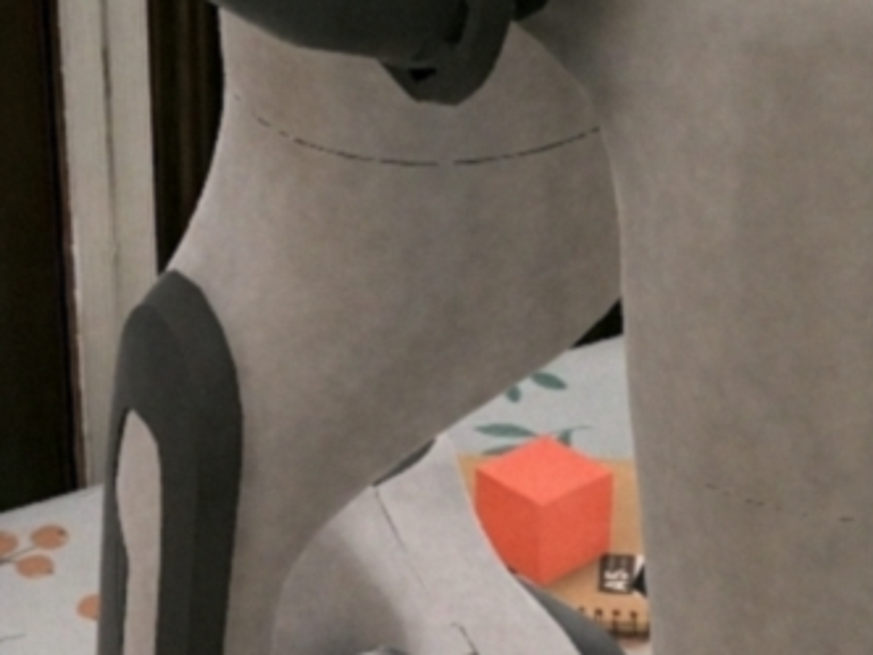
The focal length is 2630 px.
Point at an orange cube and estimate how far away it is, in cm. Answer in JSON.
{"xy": [545, 493], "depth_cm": 131.9}
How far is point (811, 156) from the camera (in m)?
0.424
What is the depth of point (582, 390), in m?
1.509
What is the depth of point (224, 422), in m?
0.647
